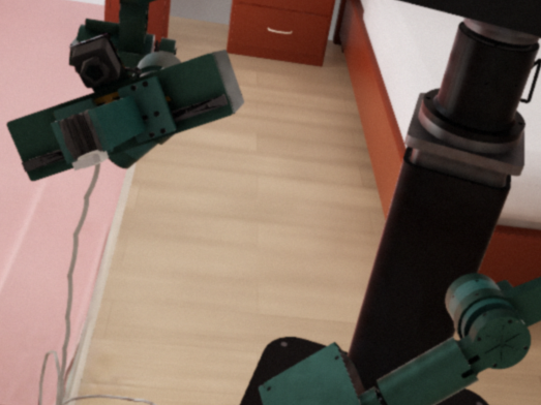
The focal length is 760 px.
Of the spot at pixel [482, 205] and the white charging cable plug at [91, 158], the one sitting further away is the spot at pixel [482, 205].
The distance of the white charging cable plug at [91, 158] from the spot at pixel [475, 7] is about 21.7 in.
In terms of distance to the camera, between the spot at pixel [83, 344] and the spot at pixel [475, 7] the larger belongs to the spot at pixel [83, 344].
